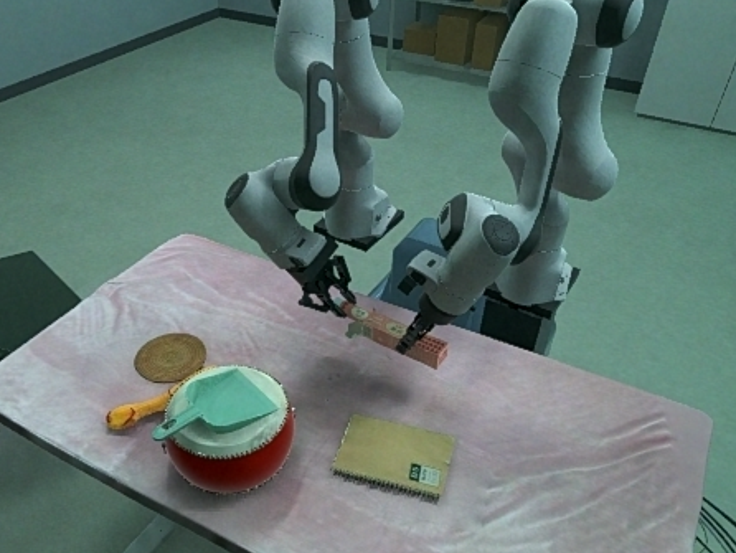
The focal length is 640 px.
The nearer to the camera, of the brown woven round coaster at <150, 362> and the point at <233, 497>, is the point at <233, 497>.
Depth-wise, of the point at <476, 504> and the point at <185, 322>, the nearer is the point at <476, 504>.
The camera is separated from the brown spiral notebook at <390, 461> by 1150 millimetres.
In the real scene, the brown woven round coaster at <150, 362> and the red drum at <245, 459> are separated by 423 millimetres, point to point.
From the lens, the red drum at <245, 459> is about 1031 millimetres away.
Of the green dustpan at <240, 400> and the point at <12, 322>, the more distant from the viewpoint is the point at <12, 322>.
The distance between the lens and the yellow rubber chicken at <124, 413> is 1194 millimetres.
The depth of the point at <319, 246> is 1183 millimetres.
